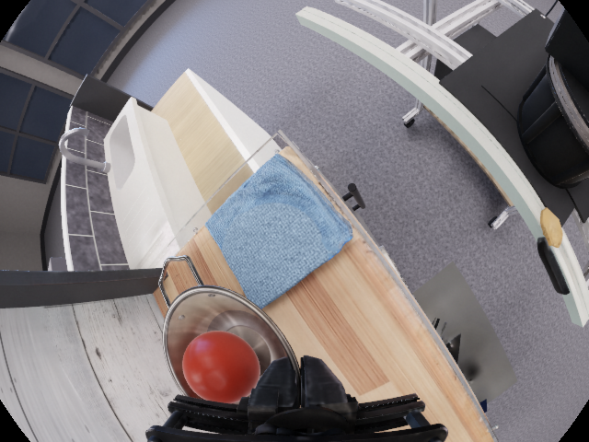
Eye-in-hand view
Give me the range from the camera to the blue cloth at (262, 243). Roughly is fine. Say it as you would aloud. twenty centimetres
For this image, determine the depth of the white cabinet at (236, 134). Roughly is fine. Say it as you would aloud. thirty-eight centimetres
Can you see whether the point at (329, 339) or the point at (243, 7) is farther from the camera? the point at (243, 7)
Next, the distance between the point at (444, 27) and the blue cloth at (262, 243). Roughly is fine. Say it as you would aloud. thirty-two centimetres
